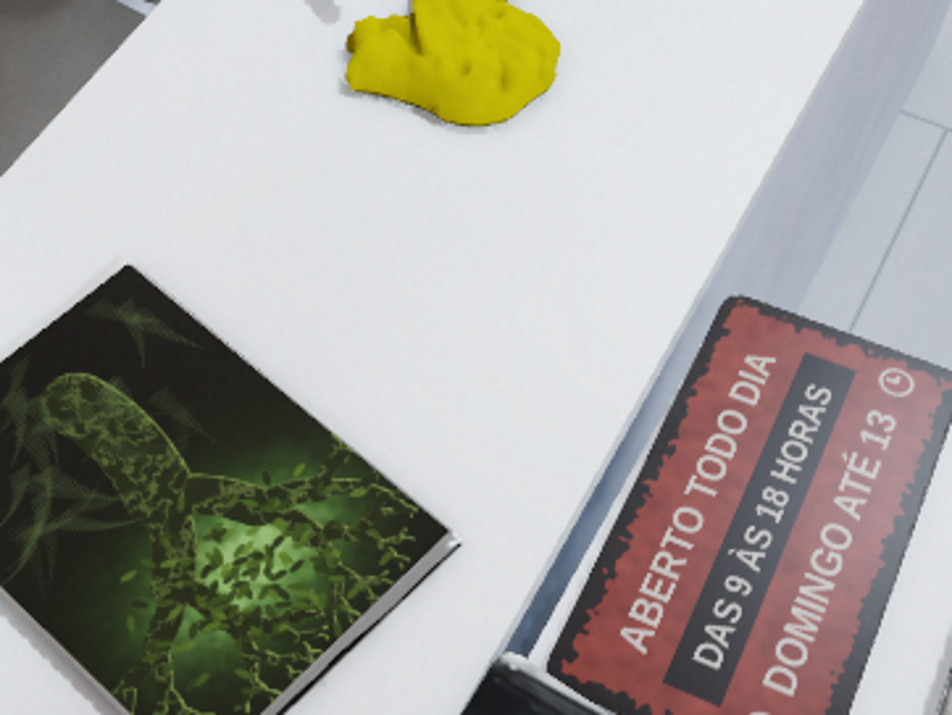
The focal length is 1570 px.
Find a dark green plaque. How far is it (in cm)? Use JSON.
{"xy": [219, 548], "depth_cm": 92.3}
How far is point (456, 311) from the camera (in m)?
1.028
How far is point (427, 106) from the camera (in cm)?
111.1
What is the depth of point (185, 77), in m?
1.135
